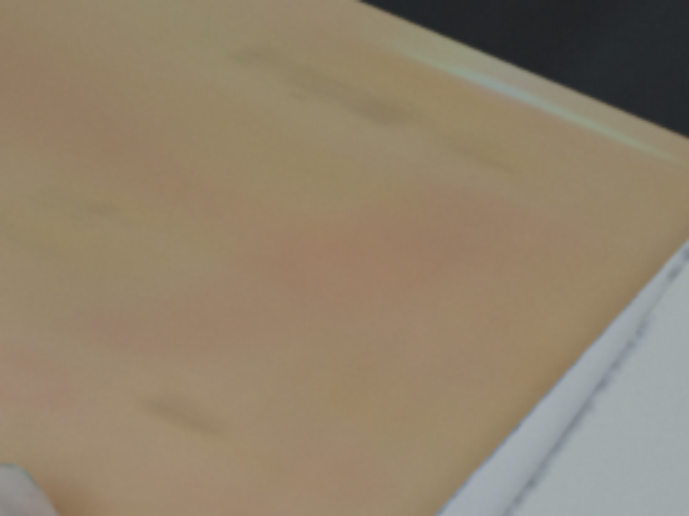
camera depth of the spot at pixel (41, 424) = 1.90 meters.
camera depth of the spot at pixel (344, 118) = 2.02 meters.
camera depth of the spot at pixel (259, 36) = 2.07 meters.
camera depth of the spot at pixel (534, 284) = 1.92 meters.
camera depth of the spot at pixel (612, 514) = 1.75 meters.
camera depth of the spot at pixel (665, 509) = 1.75 meters.
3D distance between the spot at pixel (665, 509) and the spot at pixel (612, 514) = 0.02 meters.
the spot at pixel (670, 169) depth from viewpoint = 1.96 meters.
